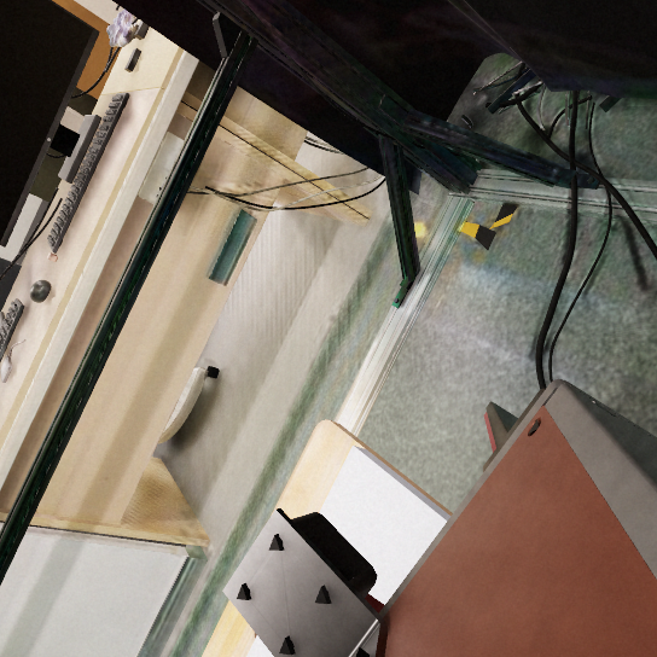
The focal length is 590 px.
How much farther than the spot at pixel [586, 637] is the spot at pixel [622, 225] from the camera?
113.1 centimetres
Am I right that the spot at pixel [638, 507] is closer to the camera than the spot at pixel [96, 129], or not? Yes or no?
yes
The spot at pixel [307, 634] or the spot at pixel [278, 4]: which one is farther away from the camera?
the spot at pixel [278, 4]
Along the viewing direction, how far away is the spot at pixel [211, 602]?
177.2 centimetres
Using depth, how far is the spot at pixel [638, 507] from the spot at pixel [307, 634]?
9.1 centimetres
